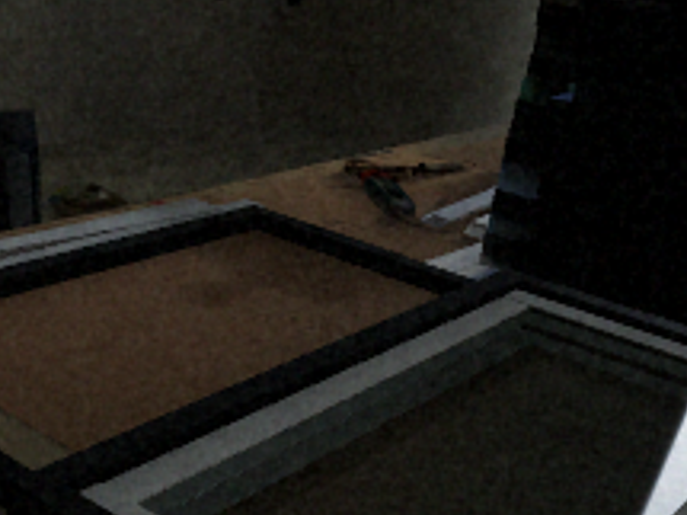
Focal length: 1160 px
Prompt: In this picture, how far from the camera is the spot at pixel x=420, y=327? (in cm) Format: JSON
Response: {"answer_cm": 97.3}

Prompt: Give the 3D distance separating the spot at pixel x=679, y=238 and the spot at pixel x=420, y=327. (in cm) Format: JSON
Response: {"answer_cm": 28.8}

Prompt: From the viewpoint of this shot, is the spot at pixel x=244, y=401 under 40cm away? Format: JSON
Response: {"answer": false}

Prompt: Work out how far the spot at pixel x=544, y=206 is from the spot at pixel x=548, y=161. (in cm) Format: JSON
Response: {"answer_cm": 4.5}

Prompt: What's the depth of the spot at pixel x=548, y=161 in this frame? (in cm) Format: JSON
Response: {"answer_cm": 117.2}

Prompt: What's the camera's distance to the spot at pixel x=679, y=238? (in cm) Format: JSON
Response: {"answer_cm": 111.5}

